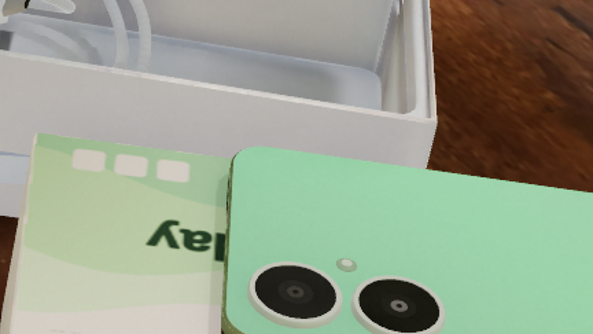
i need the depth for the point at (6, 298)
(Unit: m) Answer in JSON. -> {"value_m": 0.592}
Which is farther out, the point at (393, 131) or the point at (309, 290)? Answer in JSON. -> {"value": "point at (393, 131)"}
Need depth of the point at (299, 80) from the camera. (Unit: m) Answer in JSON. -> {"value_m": 0.696}
